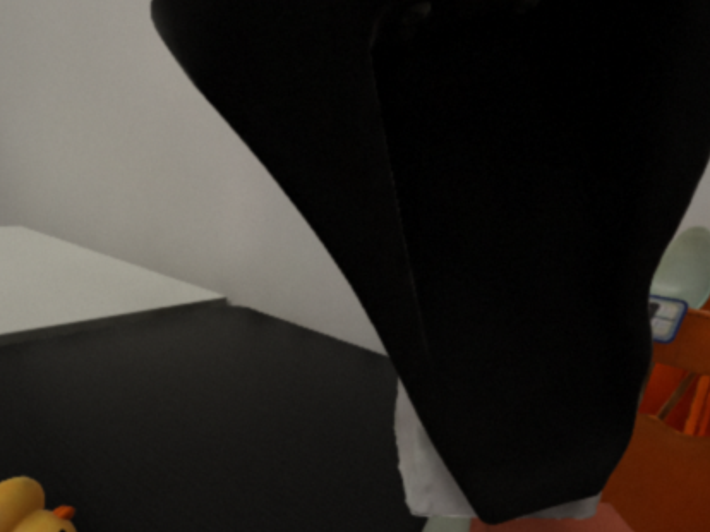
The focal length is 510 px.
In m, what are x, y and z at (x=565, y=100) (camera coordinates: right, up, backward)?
(0.023, 0.016, -0.057)

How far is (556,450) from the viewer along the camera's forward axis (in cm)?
6.6

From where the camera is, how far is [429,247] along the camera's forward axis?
59mm

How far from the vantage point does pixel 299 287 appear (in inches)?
22.67

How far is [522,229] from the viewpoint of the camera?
0.059 meters

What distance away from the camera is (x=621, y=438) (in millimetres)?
66

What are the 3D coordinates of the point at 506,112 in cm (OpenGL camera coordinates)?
(1.7, 1.4, -5.7)

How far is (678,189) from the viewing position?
0.164 ft

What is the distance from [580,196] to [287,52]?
3.6 centimetres

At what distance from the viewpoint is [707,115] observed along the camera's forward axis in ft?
0.153

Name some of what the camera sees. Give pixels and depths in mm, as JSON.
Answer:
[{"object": "yellow rubber duck", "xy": [21, 519], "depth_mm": 205}]

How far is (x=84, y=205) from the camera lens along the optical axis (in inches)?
36.29
